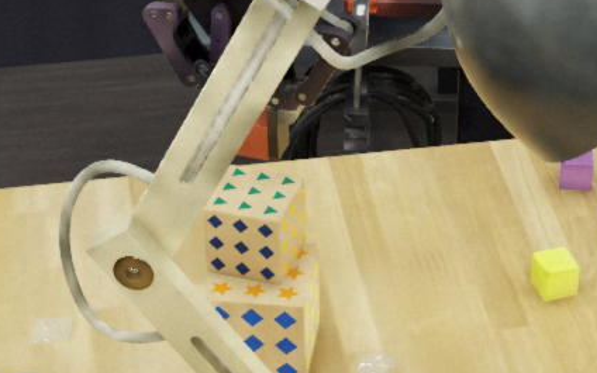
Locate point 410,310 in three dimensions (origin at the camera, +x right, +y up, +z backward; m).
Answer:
(0.080, -0.089, -1.162)

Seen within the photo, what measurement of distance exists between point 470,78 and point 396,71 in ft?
2.51

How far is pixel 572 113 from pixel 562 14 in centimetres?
4.2

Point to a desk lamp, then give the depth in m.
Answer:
(589,59), 0.625 m

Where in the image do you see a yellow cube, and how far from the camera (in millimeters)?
(562, 279), 1159 millimeters

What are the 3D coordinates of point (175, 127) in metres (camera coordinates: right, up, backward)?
(-0.207, 0.099, -2.727)

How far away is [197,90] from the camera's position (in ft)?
9.25

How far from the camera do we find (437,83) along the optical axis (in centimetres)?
265.9

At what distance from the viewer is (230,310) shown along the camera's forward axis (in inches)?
42.13

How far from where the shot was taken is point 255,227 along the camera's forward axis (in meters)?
1.05

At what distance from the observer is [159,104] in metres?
2.79

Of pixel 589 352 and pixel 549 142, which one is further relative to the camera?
pixel 589 352

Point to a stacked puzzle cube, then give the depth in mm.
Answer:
[241, 223], 1057 mm

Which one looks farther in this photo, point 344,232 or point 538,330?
point 344,232

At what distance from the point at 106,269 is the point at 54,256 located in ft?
1.30

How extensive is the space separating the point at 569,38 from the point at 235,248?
47.9 centimetres

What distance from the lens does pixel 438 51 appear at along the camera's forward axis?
54.38 inches

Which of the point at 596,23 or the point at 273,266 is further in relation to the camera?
the point at 273,266

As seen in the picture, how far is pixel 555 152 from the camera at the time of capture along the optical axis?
669 mm

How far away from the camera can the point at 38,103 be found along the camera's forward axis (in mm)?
2799
